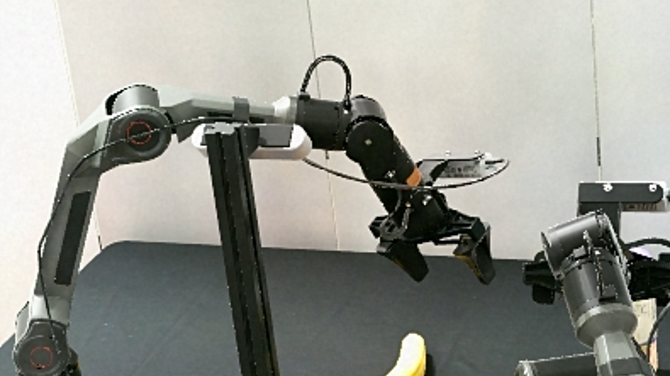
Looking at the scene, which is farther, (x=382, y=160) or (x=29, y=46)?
(x=29, y=46)

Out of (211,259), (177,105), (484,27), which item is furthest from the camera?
(211,259)

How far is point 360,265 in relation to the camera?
2.382m

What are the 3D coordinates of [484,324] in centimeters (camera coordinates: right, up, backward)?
(20.0, -18.3, -216.8)

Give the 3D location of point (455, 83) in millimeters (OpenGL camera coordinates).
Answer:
(169, 146, -2269)

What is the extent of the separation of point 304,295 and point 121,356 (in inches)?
11.03

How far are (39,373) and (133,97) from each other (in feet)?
1.089

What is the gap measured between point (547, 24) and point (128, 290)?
728 millimetres

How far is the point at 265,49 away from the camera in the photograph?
2.350 m

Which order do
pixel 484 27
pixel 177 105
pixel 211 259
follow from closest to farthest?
pixel 177 105, pixel 484 27, pixel 211 259

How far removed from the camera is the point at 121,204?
2547mm

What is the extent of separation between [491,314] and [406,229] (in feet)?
1.190

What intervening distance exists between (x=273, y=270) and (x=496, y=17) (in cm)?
50.8

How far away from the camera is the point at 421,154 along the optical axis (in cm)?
233.2

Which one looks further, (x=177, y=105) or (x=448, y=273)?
(x=448, y=273)

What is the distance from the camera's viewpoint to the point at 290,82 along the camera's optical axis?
7.734 feet

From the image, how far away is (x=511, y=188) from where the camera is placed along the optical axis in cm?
230.5

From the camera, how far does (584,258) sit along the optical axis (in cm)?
147.8

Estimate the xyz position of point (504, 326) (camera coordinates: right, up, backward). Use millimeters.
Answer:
(226, -184, -2158)

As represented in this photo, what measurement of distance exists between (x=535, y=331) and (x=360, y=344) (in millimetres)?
232

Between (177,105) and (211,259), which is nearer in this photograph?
(177,105)

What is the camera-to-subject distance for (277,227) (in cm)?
246.7

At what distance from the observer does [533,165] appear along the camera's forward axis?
2.278 meters
